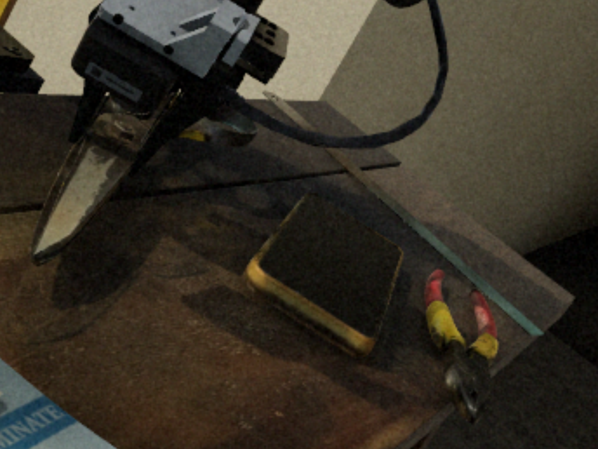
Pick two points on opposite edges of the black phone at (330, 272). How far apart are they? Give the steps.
True size: about 7.7 cm
Edges: (272, 235), (387, 309)
Apparent size = sqrt((387 - 272)^2 + (309 - 235)^2) = 137 px
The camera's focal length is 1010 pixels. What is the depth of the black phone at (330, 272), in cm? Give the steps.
Distance from the camera = focal length * true size / apparent size = 1010 * 7.7 / 137 = 56.8 cm
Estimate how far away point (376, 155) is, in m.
0.918
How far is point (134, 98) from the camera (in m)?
0.427
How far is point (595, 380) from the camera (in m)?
1.905
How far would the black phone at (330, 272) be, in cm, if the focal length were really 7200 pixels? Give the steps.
Distance from the camera = focal length * true size / apparent size = 7200 * 7.7 / 137 = 404.7 cm
